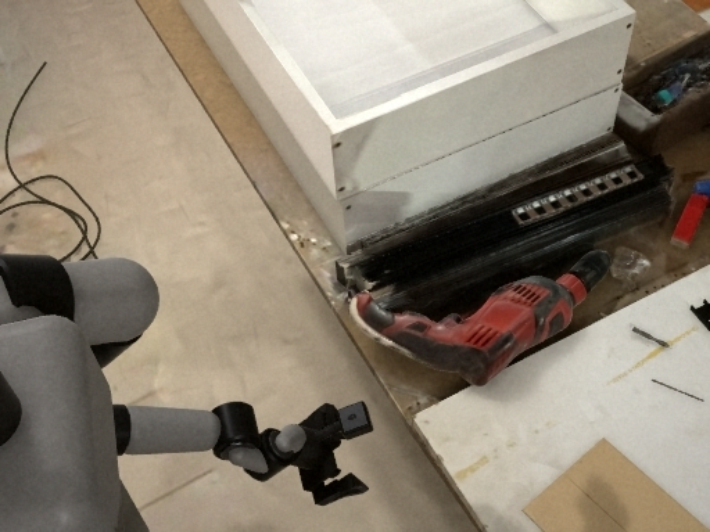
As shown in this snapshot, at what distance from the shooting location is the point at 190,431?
1.19 m

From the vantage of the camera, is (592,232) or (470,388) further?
(592,232)

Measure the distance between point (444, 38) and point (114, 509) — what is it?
3.052 ft

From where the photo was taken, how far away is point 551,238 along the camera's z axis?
4.254 feet

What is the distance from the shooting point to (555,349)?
120.0 centimetres

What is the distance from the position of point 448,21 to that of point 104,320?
808mm

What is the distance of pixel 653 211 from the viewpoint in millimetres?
1319

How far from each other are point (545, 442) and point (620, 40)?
0.56m

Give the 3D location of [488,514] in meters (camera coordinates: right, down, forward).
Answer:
(0.152, 0.282, 1.070)

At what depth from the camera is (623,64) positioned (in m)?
1.32

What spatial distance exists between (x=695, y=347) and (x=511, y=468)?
0.971 ft

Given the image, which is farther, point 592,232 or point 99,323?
point 592,232

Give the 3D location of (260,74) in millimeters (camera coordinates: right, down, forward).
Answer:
(-137, -276, 1356)

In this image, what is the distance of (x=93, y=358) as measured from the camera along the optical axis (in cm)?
78.9

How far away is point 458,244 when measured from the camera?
1283 millimetres

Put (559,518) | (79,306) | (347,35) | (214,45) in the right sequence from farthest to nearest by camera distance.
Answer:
(214,45) > (347,35) > (559,518) > (79,306)

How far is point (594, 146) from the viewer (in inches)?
55.16
